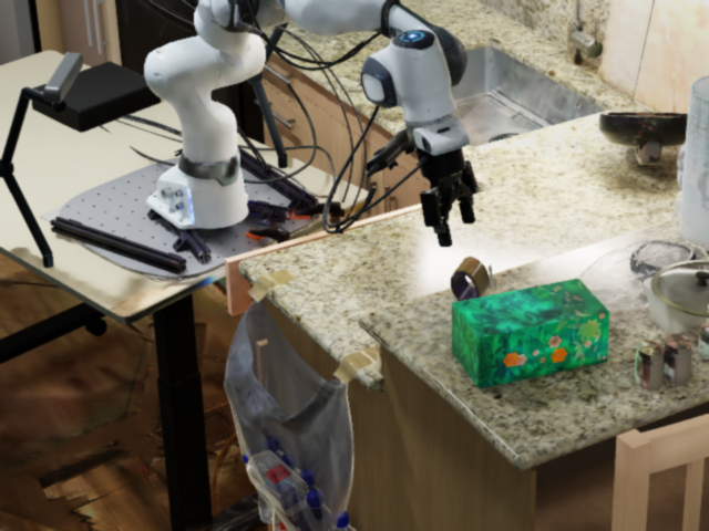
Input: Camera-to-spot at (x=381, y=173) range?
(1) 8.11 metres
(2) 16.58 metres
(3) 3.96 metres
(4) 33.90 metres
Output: 3
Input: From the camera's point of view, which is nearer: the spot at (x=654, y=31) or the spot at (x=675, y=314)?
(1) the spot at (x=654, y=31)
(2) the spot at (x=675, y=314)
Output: 2
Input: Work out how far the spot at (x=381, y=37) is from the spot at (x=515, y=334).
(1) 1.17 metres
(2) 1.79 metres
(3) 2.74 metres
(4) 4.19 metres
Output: 2
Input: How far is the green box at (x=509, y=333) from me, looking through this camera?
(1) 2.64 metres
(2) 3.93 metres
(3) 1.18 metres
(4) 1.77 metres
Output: 1
